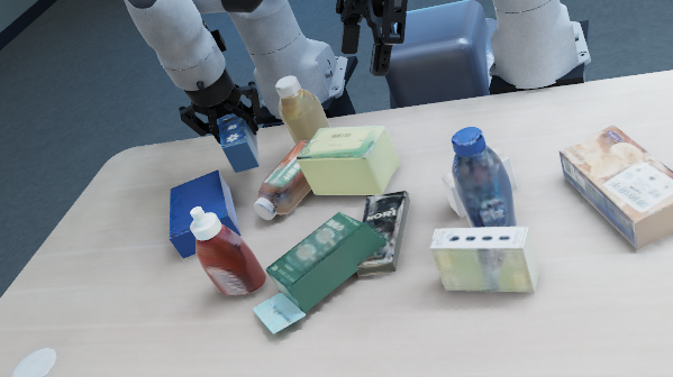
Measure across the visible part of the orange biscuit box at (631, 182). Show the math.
Physical span ≈ 10.5 cm
Endpoints: (601, 213), (656, 158)
Span in the image = √((656 - 601)² + (213 - 158)²) = 78 px
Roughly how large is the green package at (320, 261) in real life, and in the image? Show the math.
Physical span ≈ 20.5 cm
Endpoints: (257, 315), (364, 224)
Span in the image = √((364 - 257)² + (315 - 224)²) = 140 px
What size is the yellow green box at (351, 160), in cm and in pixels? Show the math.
Physical span ≈ 17.0 cm
Endpoints: (296, 160), (398, 160)
Span in the image = 398 - 296 = 102 px
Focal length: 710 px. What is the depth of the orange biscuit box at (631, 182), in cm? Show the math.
Distance = focal length × physical span / span in the image = 710 × 10.5 / 78 = 95.6 cm
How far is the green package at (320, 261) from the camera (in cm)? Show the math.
Distance = focal length × physical span / span in the image = 710 × 20.5 / 140 = 104.0 cm
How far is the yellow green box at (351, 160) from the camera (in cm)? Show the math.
Distance = focal length × physical span / span in the image = 710 × 17.0 / 102 = 118.3 cm
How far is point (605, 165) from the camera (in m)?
0.992
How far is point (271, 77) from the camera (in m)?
1.385
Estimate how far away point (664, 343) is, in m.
0.813
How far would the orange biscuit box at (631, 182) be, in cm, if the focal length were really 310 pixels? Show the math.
Distance = focal length × physical span / span in the image = 310 × 10.5 / 78 = 41.7 cm
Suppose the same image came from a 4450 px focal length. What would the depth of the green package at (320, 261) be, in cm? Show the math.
Distance = focal length × physical span / span in the image = 4450 × 20.5 / 140 = 651.6 cm
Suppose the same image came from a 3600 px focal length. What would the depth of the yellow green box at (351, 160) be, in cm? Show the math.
Distance = focal length × physical span / span in the image = 3600 × 17.0 / 102 = 600.0 cm
